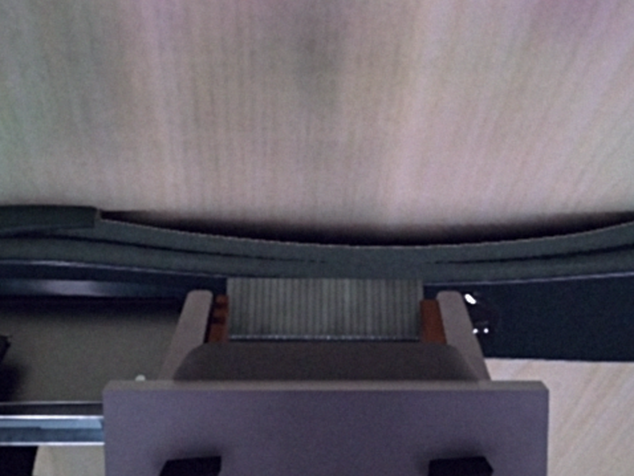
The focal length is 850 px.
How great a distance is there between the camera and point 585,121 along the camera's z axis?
0.176 meters

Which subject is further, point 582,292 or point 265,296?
point 582,292

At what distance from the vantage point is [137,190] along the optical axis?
19.3 cm

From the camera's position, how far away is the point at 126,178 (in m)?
0.189

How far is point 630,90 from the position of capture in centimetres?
16.9

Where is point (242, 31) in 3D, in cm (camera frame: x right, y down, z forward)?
(-1.4, -3.8, 15.6)

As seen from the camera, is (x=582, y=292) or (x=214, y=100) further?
(x=582, y=292)

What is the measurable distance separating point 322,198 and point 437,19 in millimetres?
55

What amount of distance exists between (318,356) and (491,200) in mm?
139

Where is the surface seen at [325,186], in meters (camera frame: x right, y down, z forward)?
(0.002, -0.012, 0.192)

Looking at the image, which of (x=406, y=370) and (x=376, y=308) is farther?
(x=376, y=308)

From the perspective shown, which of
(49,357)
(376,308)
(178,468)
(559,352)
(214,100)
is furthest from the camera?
(559,352)

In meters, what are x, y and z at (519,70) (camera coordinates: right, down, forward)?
(0.040, -0.033, 0.165)

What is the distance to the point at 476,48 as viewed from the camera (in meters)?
0.160

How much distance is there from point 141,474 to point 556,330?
17.5 centimetres

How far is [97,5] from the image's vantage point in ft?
0.497

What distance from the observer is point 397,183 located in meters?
0.191

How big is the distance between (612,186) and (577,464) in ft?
0.542

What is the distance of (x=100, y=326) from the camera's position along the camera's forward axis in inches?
7.70

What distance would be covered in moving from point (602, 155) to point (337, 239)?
0.065 meters

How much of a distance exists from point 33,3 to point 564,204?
123mm

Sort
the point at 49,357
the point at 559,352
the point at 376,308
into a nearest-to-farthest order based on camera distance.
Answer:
the point at 376,308 → the point at 49,357 → the point at 559,352

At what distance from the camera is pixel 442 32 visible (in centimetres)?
15.7
